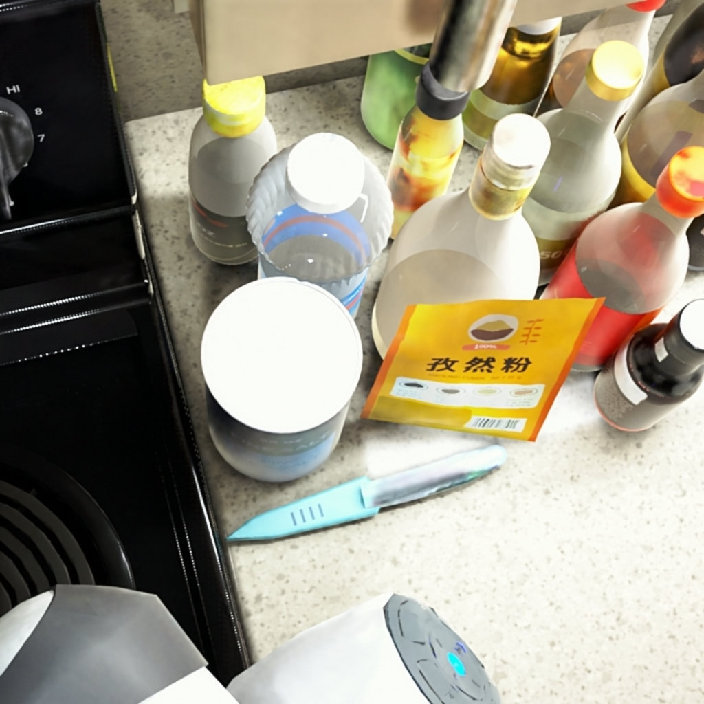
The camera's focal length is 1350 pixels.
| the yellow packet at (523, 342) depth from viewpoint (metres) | 0.786 |
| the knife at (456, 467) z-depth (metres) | 0.866 |
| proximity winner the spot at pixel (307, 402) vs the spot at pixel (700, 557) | spot at pixel (307, 402) |
